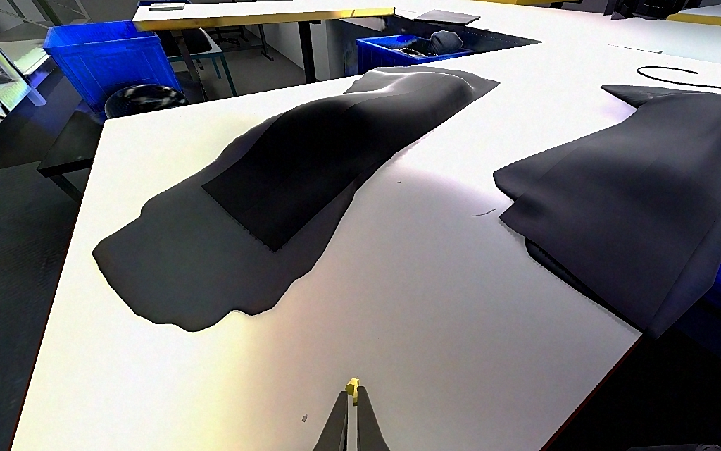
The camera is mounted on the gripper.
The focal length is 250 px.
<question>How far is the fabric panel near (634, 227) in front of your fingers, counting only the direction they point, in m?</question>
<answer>Around 0.109 meters.</answer>
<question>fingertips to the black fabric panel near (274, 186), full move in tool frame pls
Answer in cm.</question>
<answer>8.2 centimeters to the left; 8.2 centimeters up; 15.9 centimeters forward.</answer>
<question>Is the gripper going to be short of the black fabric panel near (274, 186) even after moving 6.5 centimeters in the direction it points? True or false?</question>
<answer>True.</answer>
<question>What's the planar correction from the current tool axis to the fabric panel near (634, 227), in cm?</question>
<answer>23.3 centimeters to the right; 5.2 centimeters up.</answer>
